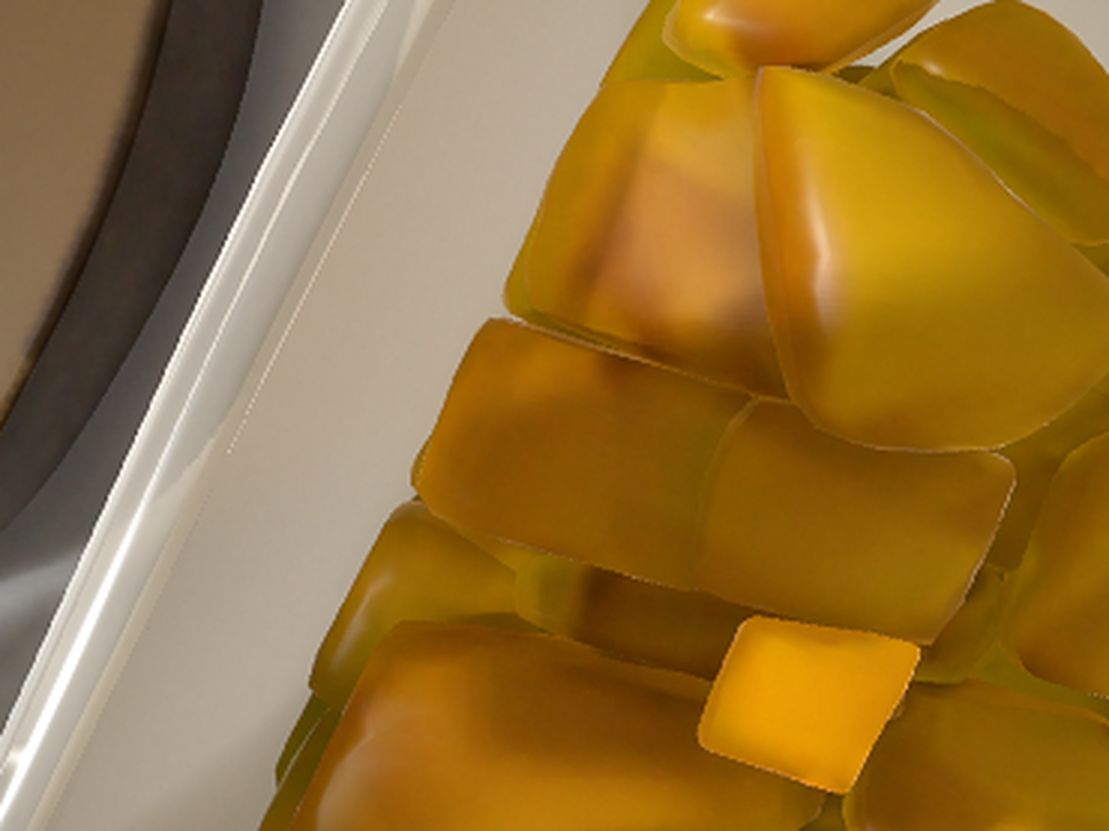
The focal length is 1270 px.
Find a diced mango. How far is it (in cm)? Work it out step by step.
Location: (588, 463)
Opposite edges: (442, 408), (700, 489)
Apparent size = √((700 - 442)² + (489 - 408)²) = 270 px
Actual size ≈ 3.0 cm
Depth = focal length × actual size / apparent size = 1270 × 3.0 / 270 = 14.1 cm
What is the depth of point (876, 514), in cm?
12.8
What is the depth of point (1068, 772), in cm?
14.0
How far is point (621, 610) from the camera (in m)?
0.15
